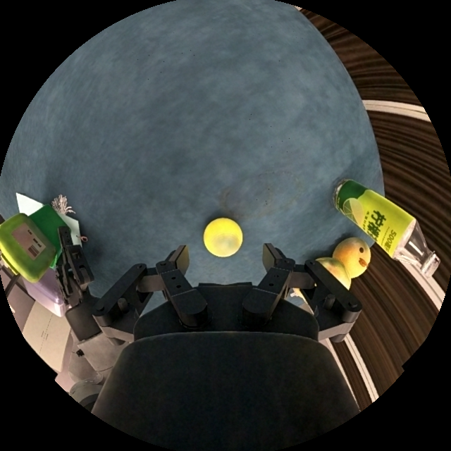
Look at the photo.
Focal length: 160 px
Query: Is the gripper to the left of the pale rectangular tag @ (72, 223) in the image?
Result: no
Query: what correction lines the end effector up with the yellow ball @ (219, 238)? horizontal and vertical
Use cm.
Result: Shift 0.7cm to the left and 0.5cm up.
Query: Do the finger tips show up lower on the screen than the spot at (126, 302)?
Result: No.
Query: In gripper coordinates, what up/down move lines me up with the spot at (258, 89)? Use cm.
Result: Move 18.4cm up.
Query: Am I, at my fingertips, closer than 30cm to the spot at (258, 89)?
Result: yes
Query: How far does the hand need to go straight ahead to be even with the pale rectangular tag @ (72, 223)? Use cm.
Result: 2.4cm ahead.
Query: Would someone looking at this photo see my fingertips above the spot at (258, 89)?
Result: No.
